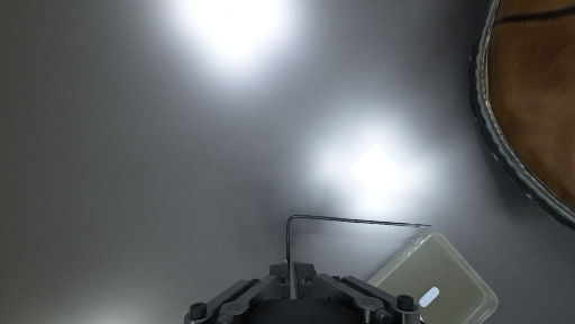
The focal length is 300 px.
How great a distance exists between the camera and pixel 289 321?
11.4 centimetres

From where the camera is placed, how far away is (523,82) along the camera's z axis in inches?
8.16

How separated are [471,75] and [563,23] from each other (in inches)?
2.59

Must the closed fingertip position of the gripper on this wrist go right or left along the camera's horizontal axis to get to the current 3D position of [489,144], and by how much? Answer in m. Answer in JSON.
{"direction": "right", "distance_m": 0.163}

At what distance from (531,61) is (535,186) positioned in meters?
0.088

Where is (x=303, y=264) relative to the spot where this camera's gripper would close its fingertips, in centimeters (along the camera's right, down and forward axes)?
(0.9, -1.1, -3.8)

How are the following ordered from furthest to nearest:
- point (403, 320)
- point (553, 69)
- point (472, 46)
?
point (472, 46) → point (553, 69) → point (403, 320)

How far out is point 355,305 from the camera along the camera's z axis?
0.374 feet

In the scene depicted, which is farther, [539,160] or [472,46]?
[472,46]

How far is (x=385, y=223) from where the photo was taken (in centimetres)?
22.1

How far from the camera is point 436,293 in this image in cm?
24.3

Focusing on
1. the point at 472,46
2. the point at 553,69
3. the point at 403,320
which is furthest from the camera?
the point at 472,46

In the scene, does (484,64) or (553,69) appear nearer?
(553,69)

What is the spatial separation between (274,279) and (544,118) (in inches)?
8.27

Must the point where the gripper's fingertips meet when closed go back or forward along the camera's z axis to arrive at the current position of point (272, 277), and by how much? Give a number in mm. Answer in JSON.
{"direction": "back", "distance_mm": 81}

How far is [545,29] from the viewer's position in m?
0.191

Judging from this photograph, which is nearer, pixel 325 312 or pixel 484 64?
pixel 325 312

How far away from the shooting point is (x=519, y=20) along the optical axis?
0.201m

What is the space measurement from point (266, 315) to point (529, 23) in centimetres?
24.2

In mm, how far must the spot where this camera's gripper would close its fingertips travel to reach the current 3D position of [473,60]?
221

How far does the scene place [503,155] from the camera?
230 millimetres

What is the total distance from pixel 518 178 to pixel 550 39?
0.321ft

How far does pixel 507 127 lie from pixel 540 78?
39 millimetres

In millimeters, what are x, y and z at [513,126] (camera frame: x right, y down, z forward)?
(166, -26, 216)

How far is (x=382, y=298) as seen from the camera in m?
0.118

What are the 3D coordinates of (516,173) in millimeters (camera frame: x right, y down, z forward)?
(175, 9, 226)

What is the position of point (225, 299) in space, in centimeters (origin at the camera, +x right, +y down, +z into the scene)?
(-2.5, 5.6, 11.9)
